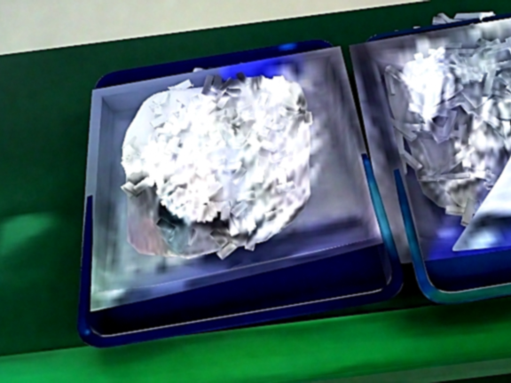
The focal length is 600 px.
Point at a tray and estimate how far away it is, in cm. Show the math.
Pixel: (121, 296)
Edge pixels: (84, 213), (371, 166)
Span in the image = √((371 - 84)² + (213 - 166)²) = 291 px
Physical span ≈ 25.8 cm
Distance from the camera = focal length × physical span / span in the image = 600 × 25.8 / 291 = 53.2 cm
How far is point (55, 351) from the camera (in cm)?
49.1
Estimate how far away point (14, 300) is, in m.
0.53
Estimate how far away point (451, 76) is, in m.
0.60
